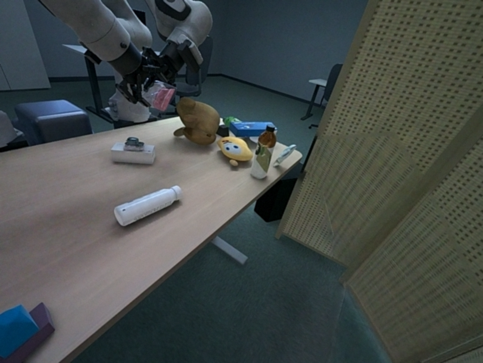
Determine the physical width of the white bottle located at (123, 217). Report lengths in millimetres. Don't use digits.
forty-eight millimetres

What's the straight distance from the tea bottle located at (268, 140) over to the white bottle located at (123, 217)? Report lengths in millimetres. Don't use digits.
four hundred eighty-three millimetres

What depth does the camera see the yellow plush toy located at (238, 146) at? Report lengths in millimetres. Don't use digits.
eight hundred forty-one millimetres

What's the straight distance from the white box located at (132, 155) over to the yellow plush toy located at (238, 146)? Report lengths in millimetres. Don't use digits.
three hundred eighty-eight millimetres

